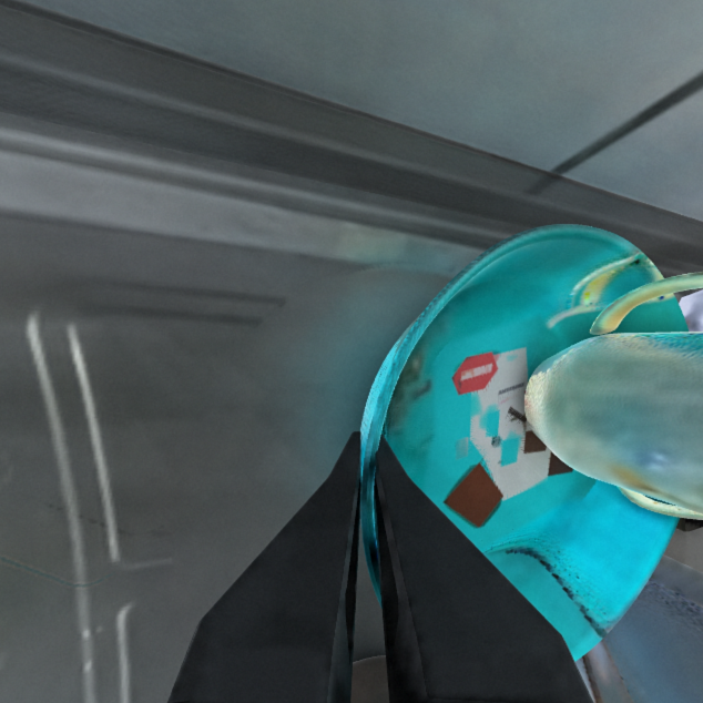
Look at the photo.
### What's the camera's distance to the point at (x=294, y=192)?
147mm

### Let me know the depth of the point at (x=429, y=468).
139mm

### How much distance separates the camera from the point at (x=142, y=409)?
123mm

